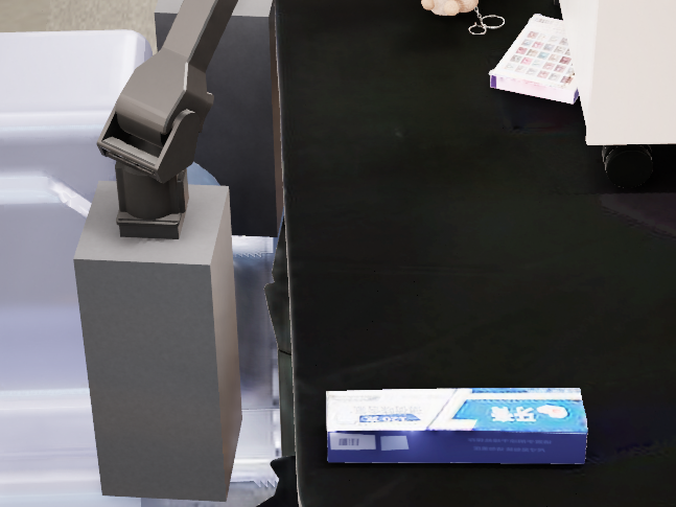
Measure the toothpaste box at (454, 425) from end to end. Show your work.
Real size ≈ 23.1 cm
Edges: (326, 425), (587, 425)
Size in the image = 587 - 326 = 261 px
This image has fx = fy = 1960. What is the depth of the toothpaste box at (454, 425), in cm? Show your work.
Depth = focal length * real size / size in the image = 1960 * 23.1 / 261 = 173.5 cm
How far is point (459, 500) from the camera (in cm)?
171.1
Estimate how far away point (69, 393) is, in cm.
233.7
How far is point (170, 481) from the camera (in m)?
2.17
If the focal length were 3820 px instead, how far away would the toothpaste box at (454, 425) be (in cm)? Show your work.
Depth = focal length * real size / size in the image = 3820 * 23.1 / 261 = 338.1 cm
